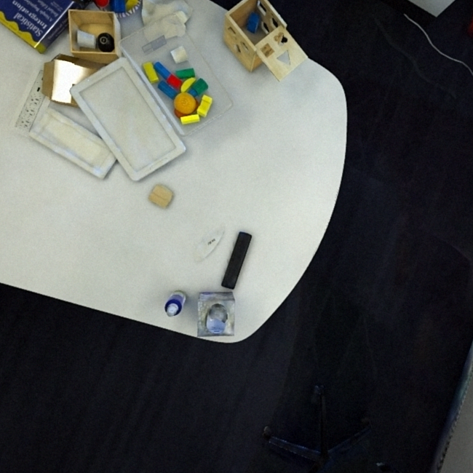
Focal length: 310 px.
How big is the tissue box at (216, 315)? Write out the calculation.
Physical size ≈ 15.5 cm
Edge pixels: (216, 291), (216, 336)
Size in pixels = 336 - 291 = 45 px
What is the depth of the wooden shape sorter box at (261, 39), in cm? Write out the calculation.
Physical size ≈ 19.7 cm
Edge pixels: (238, 58), (284, 22)
Size in pixels = √((284 - 238)² + (58 - 22)²) = 58 px
Distance = focal length × physical size / size in pixels = 310 × 19.7 / 58 = 105.3 cm
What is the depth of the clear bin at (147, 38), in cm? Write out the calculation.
Physical size ≈ 20.4 cm
Edge pixels: (149, 91), (203, 56)
Size in pixels = √((203 - 149)² + (91 - 56)²) = 64 px
Distance = focal length × physical size / size in pixels = 310 × 20.4 / 64 = 98.8 cm
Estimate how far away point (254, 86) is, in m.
1.11
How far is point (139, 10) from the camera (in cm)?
103.9
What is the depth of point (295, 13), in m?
1.91
